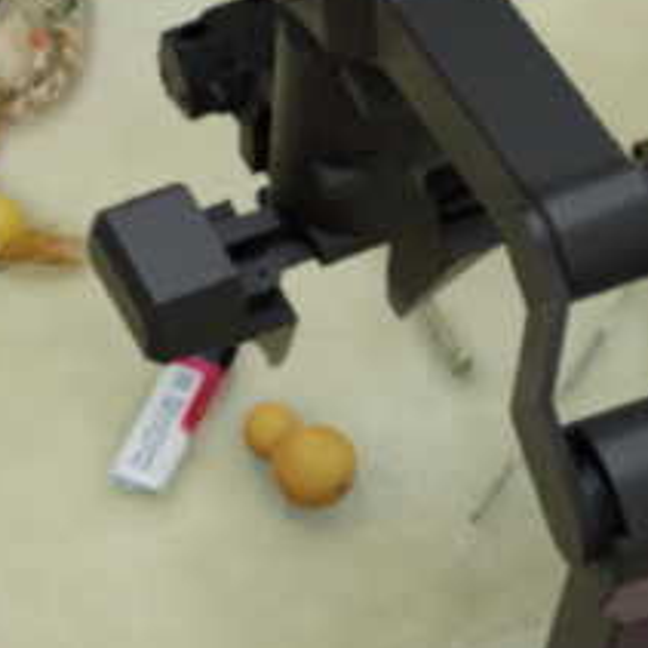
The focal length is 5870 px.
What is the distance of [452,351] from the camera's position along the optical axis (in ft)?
7.80

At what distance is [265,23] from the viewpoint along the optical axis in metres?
2.18

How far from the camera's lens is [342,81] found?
2.07 meters

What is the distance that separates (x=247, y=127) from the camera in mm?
2157

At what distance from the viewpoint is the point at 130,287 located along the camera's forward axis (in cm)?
214.0

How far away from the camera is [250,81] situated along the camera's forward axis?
215.9cm

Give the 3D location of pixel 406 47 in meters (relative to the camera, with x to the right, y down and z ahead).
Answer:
(0.028, -0.093, 1.974)

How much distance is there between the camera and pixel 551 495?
1900 millimetres

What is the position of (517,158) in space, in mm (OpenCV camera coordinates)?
(63, -54, 1914)

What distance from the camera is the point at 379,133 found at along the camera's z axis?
209.7 centimetres

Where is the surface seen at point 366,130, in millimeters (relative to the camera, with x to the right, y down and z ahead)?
(15, -69, 2094)

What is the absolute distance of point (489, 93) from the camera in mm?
1940

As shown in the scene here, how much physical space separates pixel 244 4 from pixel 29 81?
266 millimetres
